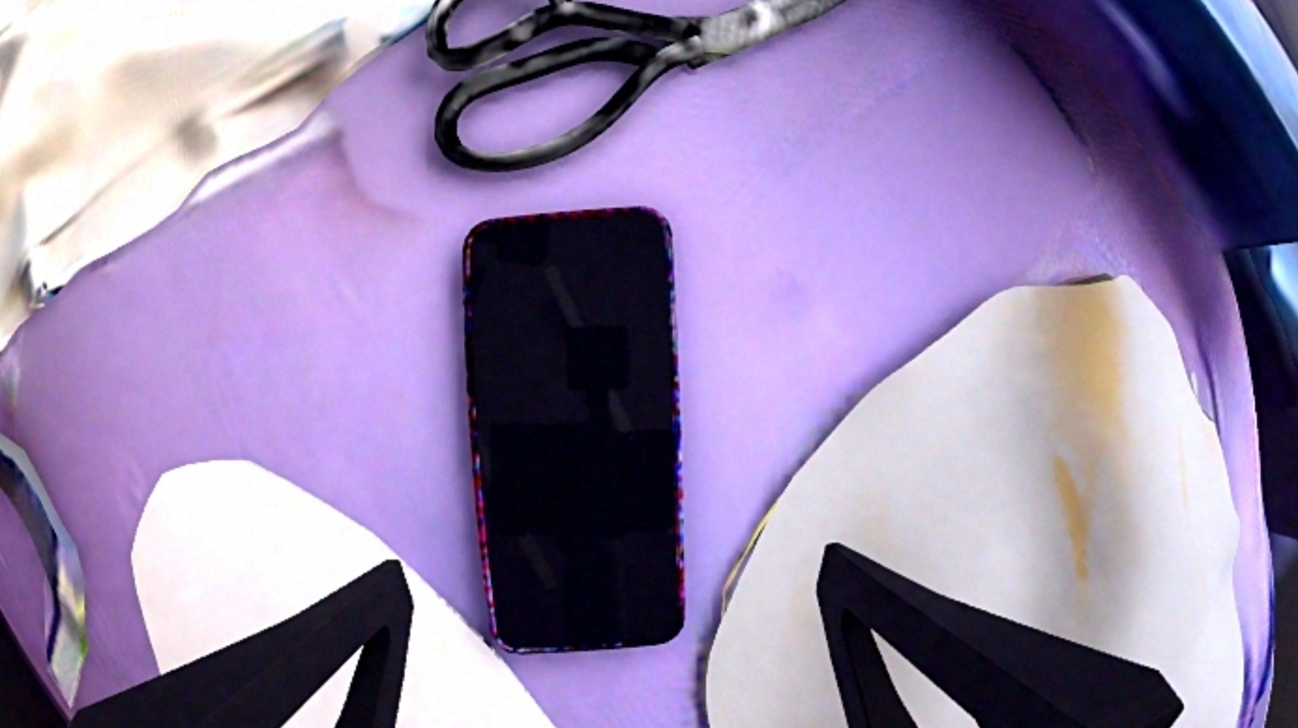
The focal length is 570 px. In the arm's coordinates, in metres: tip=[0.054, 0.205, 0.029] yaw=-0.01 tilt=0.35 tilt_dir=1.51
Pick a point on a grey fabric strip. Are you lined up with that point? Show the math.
Grey fabric strip: pixel (70, 592)
Spot straight below the gripper: (607, 492)
Offset right in the picture ≈ -0.291 m
Offset up in the picture ≈ -0.060 m
Picture right, in the arm's axes = (cos(yaw), sin(yaw)) = (cos(-0.01), sin(-0.01)) = (1.000, -0.010)
Picture up, in the arm's axes = (-sin(yaw), cos(yaw)) = (0.010, 1.000)
Move = offset right × picture right + offset up × picture up = -0.291 × (1.000, -0.010) + (-0.060) × (0.010, 1.000) = (-0.292, -0.057) m
New position = tip + move = (0.054, 0.205) + (-0.292, -0.057) = (-0.238, 0.148) m
Length of the move = √((-0.292)² + (-0.057)²) = 0.298 m
Lined up (within 0.02 m)? 0.298 ≥ 0.02, so no
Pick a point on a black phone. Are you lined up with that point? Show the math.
Black phone: pixel (581, 315)
Spot straight below the gripper: (607, 492)
Offset right in the picture ≈ -0.007 m
Offset up in the picture ≈ 0.061 m
Picture right, in the arm's axes = (cos(yaw), sin(yaw)) = (cos(-0.01), sin(-0.01)) = (1.000, -0.010)
Picture up, in the arm's axes = (-sin(yaw), cos(yaw)) = (0.010, 1.000)
Move = offset right × picture right + offset up × picture up = -0.007 × (1.000, -0.010) + 0.061 × (0.010, 1.000) = (-0.006, 0.061) m
New position = tip + move = (0.054, 0.205) + (-0.006, 0.061) = (0.048, 0.266) m
Length of the move = √((-0.006)² + 0.061²) = 0.061 m
Lined up (within 0.02 m)? 0.061 ≥ 0.02, so no
